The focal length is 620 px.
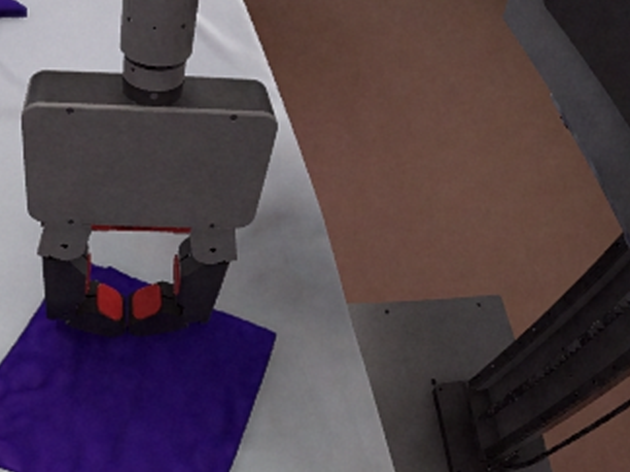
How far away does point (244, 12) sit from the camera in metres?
0.973

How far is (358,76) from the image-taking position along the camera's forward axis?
2.194 metres

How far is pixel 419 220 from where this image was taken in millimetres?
1859

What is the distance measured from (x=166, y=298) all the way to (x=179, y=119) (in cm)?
23.1

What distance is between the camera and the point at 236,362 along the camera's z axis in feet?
2.022

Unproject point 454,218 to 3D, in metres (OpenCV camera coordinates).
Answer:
(0.428, -0.043, 1.903)

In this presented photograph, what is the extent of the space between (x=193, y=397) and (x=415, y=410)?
54.8 cm

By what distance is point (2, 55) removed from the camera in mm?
776

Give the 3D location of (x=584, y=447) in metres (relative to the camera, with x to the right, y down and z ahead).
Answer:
(0.749, 0.582, 1.552)

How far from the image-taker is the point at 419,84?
7.416 ft

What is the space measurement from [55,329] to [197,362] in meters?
0.144

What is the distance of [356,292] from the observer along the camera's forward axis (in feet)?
5.418

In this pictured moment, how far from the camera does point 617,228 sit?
2090 millimetres

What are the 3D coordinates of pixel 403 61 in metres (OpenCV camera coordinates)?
(0.355, -0.650, 2.325)

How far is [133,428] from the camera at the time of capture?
54.0 cm
